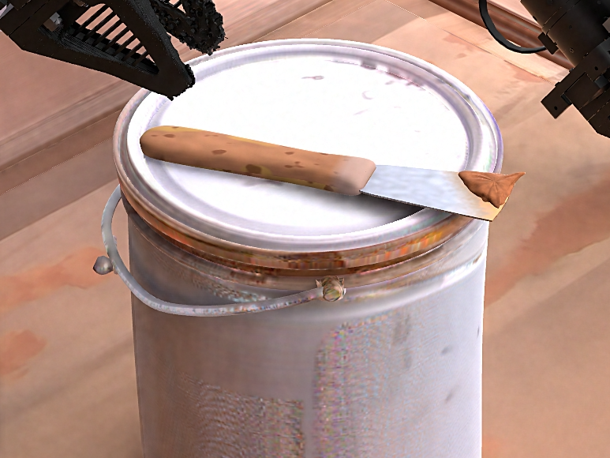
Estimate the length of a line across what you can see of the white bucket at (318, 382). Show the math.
Physical size ≈ 17.2 cm
Opposite edges: (135, 373), (481, 406)
Apparent size = √((481 − 135)² + (406 − 373)²) = 348 px
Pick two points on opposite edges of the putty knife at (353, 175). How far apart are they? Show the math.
Physical size ≈ 17.9 cm
Opposite edges: (141, 147), (508, 197)
Apparent size = √((508 − 141)² + (197 − 147)²) = 370 px
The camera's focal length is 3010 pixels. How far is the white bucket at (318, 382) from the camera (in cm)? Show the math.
Distance = focal length × physical size ÷ apparent size = 3010 × 17.2 ÷ 348 = 148.8 cm
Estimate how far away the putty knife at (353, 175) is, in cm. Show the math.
Distance = focal length × physical size ÷ apparent size = 3010 × 17.9 ÷ 370 = 145.6 cm
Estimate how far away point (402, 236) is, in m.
1.387
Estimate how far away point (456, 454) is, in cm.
149.7
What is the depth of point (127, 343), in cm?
164.3
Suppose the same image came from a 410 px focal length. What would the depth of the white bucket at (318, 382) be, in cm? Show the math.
Distance = focal length × physical size ÷ apparent size = 410 × 17.2 ÷ 348 = 20.3 cm
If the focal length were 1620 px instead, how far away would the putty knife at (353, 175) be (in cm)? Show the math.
Distance = focal length × physical size ÷ apparent size = 1620 × 17.9 ÷ 370 = 78.4 cm
